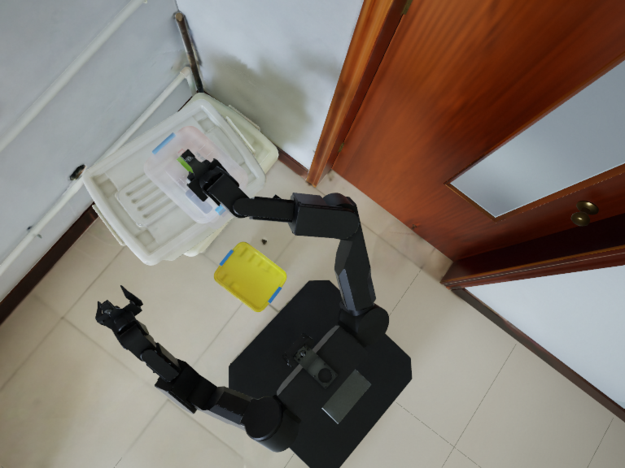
[request] Where along the depth axis is the dark brown rod at x=194, y=66, counting from the camera? Reply in plain English.
[reply] Looking through the camera, the dark brown rod at x=194, y=66 is about 1.83 m away.
[request] Estimate how far from the lens the white pipe at x=140, y=121 is. Reply in plain English.
[reply] The distance between the lens and the white pipe at x=140, y=121 is 1.75 m.
[request] How far from the camera would you say the point at x=512, y=116 is? Reply in plain English.
[reply] The photo places the point at x=512, y=116 at a depth of 1.13 m.
[request] I'm wondering how far the point at x=340, y=162 is from the dark brown rod at x=194, y=66. Reply in plain English.
[reply] Between the dark brown rod at x=194, y=66 and the point at x=340, y=162, the distance is 0.77 m.
[request] From where this photo was taken, how far away is the point at x=211, y=164? Reply in plain English.
[reply] The point at x=211, y=164 is at a depth of 1.11 m.
[request] the depth at the point at x=251, y=248? Reply in plain English.
[reply] The depth at the point at x=251, y=248 is 1.93 m.
